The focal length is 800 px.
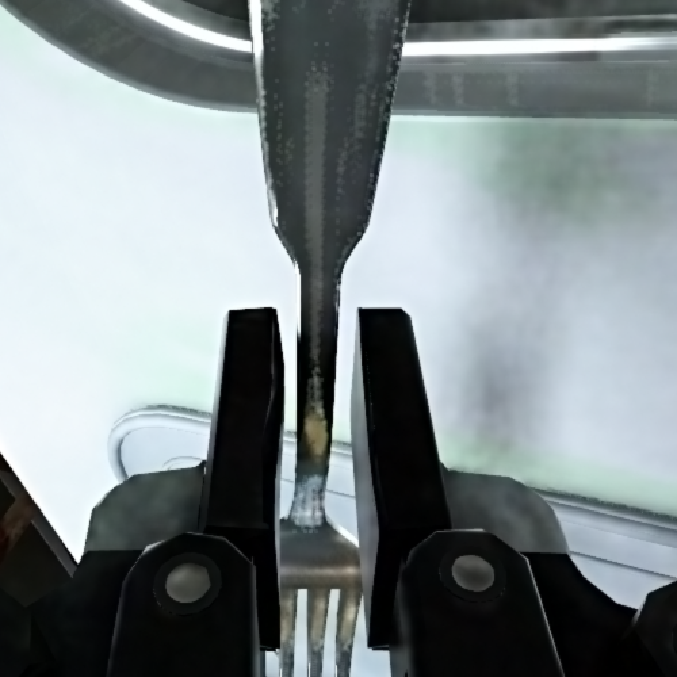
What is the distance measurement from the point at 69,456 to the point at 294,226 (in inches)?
9.16

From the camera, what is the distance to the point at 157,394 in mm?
243

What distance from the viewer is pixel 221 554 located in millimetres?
72

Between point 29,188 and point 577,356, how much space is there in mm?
137

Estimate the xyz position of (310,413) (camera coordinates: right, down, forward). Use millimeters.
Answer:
(-4, 10, 107)

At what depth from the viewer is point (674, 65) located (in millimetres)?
138

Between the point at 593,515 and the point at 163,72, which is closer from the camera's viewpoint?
the point at 163,72

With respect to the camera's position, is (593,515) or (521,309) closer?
(521,309)

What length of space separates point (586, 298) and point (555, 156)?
3.3cm

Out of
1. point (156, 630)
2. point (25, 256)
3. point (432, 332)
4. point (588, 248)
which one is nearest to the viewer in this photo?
point (156, 630)

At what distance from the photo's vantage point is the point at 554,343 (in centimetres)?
17.1

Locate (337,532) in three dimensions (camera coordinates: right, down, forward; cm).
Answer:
(0.0, 3.3, 13.7)

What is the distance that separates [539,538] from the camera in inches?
3.21

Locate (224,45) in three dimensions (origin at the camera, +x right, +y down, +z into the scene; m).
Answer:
(-0.025, -0.064, 0.171)

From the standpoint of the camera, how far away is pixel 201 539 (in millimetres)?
73

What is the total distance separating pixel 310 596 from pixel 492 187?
83mm

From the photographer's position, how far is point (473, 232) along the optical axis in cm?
15.8

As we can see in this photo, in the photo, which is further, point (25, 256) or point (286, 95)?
point (25, 256)

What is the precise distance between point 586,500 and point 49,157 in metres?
0.154

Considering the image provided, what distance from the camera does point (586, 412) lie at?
0.598ft

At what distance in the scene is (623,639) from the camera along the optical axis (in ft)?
0.230

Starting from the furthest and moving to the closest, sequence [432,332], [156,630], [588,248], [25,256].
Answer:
1. [25,256]
2. [432,332]
3. [588,248]
4. [156,630]

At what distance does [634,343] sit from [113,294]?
0.431 ft
